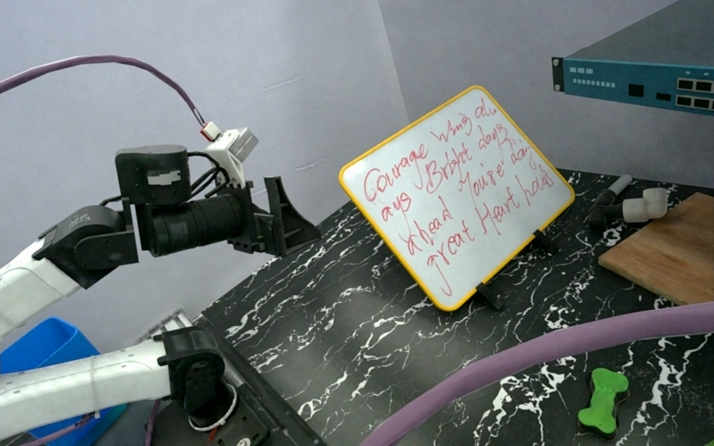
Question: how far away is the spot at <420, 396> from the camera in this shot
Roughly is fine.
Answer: approx. 0.13 m

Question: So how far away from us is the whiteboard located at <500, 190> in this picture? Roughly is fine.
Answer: approx. 0.69 m

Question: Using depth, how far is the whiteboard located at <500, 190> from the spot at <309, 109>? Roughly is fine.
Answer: approx. 0.48 m

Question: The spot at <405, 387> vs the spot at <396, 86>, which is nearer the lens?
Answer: the spot at <405, 387>

